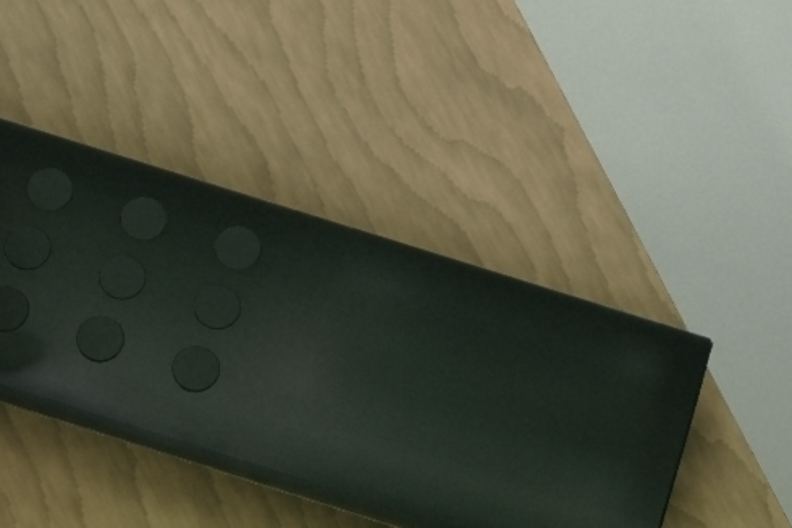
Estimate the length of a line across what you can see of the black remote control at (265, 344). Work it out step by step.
True size ≈ 4.0 cm
Opposite edges: (226, 471), (306, 213)
Apparent size = sqrt((306 - 226)^2 + (471 - 213)^2) = 270 px
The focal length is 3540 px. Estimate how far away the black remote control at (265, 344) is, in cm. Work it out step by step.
Distance = focal length * true size / apparent size = 3540 * 4.0 / 270 = 52.4 cm
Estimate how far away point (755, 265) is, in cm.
70.3
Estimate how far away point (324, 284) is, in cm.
49.9
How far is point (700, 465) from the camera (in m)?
0.518
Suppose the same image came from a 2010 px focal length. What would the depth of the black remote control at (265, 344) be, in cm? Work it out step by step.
Distance = focal length * true size / apparent size = 2010 * 4.0 / 270 = 29.8 cm
